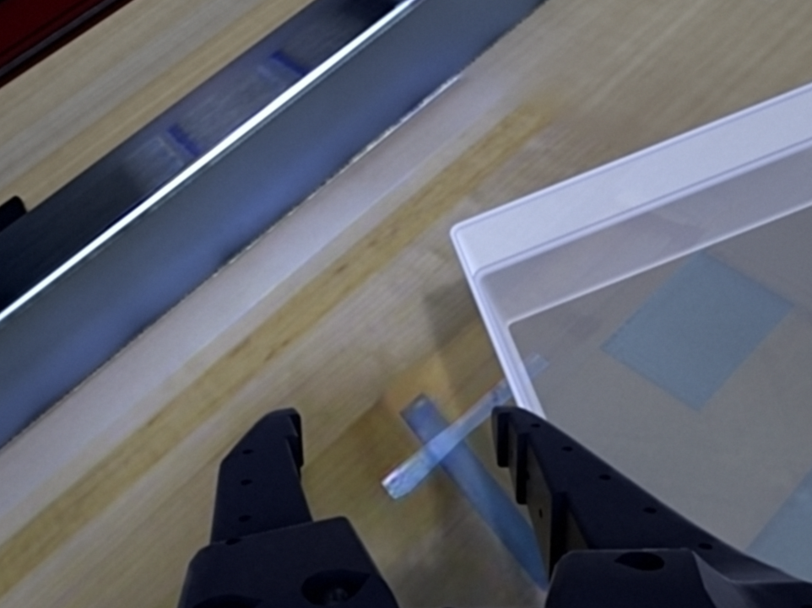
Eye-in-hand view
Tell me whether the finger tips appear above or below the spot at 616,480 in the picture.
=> Above
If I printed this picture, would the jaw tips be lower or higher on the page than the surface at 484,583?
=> Higher
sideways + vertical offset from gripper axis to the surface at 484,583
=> Right by 1.9 cm and down by 7.1 cm
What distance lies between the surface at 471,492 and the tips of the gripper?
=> Around 8.1 cm
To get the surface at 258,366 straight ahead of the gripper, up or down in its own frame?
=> Down
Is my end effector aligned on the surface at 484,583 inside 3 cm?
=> No
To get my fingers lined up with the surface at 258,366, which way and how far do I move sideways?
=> Left by 5.9 cm
